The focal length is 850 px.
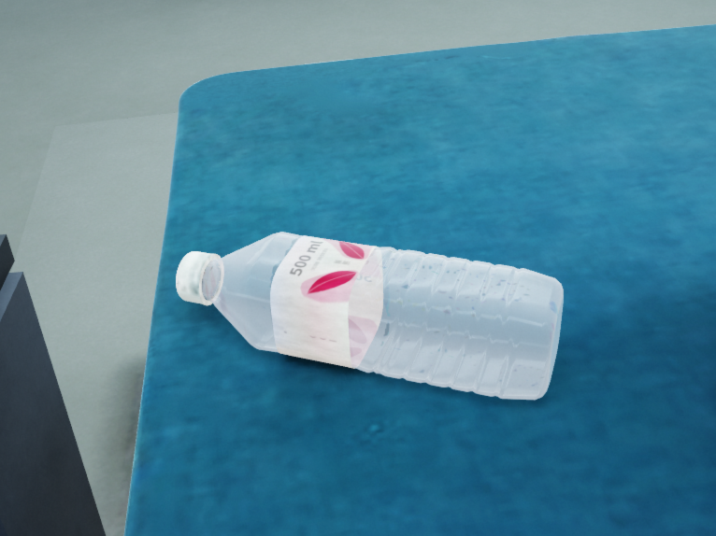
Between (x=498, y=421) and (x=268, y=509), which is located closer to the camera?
(x=268, y=509)

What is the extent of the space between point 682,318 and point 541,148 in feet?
0.77

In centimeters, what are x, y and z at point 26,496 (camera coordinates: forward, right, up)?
(56.4, -22.0, -15.2)

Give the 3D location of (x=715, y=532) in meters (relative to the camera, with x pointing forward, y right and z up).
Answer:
(0.383, 0.159, -0.118)

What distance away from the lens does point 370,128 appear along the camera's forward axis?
2.451 ft

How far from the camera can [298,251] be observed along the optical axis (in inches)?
18.79

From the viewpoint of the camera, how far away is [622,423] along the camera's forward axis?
0.44 metres

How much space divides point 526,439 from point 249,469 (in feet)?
0.46

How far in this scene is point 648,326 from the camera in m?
0.50

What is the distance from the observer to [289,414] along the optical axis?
45.6 centimetres

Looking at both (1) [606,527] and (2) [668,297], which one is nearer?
(1) [606,527]

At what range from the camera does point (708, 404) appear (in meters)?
0.45

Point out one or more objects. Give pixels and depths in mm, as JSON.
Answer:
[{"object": "clear plastic bottle", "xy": [415, 325], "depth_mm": 438}]

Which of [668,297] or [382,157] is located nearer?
[668,297]

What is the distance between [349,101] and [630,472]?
483mm

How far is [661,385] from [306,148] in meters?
0.37

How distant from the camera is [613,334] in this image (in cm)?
49.9

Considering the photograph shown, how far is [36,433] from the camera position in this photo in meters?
0.59
